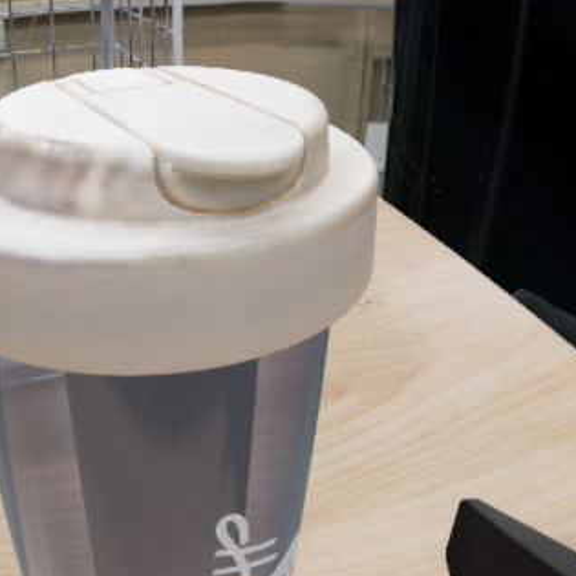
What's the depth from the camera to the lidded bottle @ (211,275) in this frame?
8.3 centimetres
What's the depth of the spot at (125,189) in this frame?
8.3 centimetres
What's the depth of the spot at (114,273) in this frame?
8.0 centimetres
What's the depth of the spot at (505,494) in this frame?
28.0 centimetres
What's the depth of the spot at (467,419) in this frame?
32.3 centimetres
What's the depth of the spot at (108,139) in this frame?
8.4 centimetres
